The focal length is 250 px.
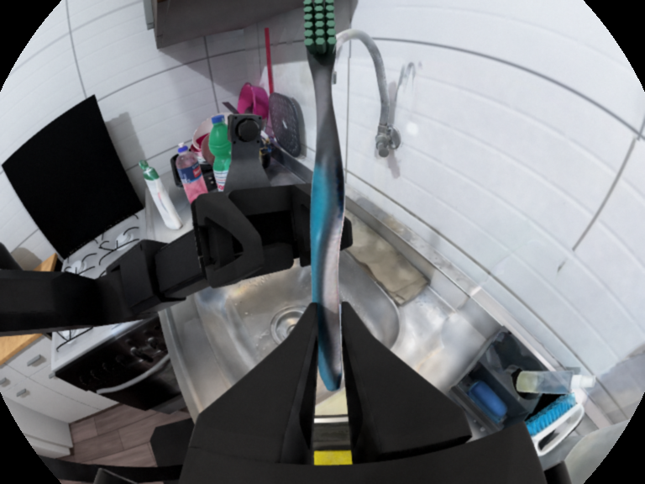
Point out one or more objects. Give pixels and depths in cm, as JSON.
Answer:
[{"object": "clear spray bottle", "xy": [525, 383], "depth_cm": 26.9}, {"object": "beige folded cloth", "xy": [395, 264], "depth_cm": 52.8}, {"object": "cream cleaner bottle", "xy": [154, 190], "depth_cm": 54.1}, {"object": "tap spout", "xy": [379, 71], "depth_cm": 31.5}, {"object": "black perforated panel", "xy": [287, 130], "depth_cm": 73.3}]

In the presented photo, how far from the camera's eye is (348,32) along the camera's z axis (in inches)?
9.30

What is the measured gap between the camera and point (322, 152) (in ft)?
0.29

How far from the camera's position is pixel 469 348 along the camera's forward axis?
38.3 cm

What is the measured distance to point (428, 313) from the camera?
0.45 metres

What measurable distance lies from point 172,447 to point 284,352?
4.190 feet

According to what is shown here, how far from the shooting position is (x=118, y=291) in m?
0.31

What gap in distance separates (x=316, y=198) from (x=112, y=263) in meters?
0.44

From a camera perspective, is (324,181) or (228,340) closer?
(324,181)

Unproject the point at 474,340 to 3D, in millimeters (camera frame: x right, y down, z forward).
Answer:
(299, 194, 392)

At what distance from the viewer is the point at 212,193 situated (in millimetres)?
154

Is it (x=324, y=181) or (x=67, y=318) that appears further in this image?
(x=67, y=318)

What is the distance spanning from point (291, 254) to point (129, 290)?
0.31 meters

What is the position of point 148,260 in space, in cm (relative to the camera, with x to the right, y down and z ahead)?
(-26.5, 2.7, 30.7)

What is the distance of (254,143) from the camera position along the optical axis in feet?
0.63

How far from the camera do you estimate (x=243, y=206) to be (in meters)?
0.17

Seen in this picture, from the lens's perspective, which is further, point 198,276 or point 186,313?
point 186,313

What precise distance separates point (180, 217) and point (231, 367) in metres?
0.51
